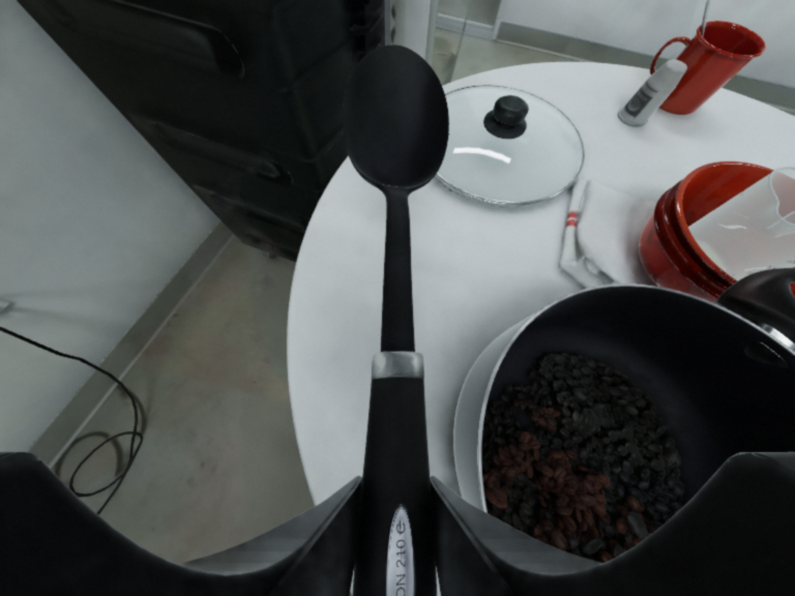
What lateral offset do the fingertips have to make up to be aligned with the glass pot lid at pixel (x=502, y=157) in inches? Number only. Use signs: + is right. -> 5.6
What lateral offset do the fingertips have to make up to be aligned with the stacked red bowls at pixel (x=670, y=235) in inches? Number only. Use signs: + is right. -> 10.6
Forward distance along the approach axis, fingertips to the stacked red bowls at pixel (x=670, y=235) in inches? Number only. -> 6.9
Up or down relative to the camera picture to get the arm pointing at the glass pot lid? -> up
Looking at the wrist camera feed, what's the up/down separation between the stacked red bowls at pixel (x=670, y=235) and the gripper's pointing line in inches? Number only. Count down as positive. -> -3.7
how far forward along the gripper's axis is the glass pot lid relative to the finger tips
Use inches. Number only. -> 11.7
